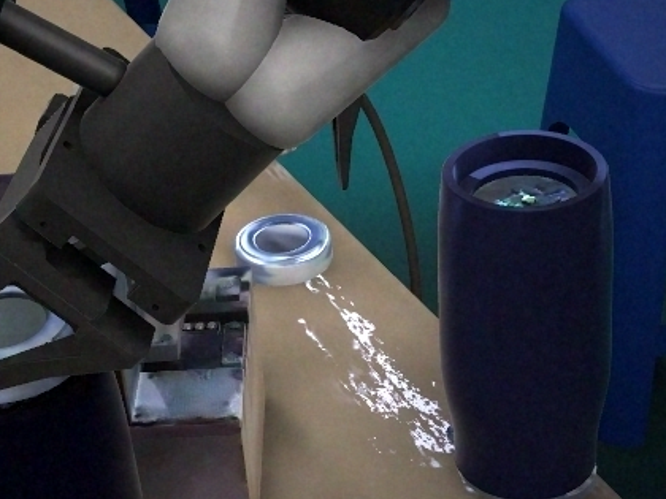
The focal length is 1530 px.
Operator: Camera distance of the silvery round disc near [270, 259] (inches)?
Robot: 35.8 inches.
Operator: camera to the spot at pixel [654, 119] distance pls
Answer in inches.
Robot: 67.2 inches.
Operator: Any idea how far the silvery round disc near [270, 259] is from the dark blue round case near [551, 322] (inches)?
Robot: 10.8 inches.
Operator: How much more distant than the dark blue round case near [551, 322] is the spot at pixel [606, 41] (inches)?
Robot: 44.5 inches.
Operator: Depth reading at the spot at pixel [433, 206] (inches)?
Robot: 94.0 inches.
Operator: Let me know the depth of the spot at pixel [24, 409]. Answer in inches.
Robot: 22.7 inches.
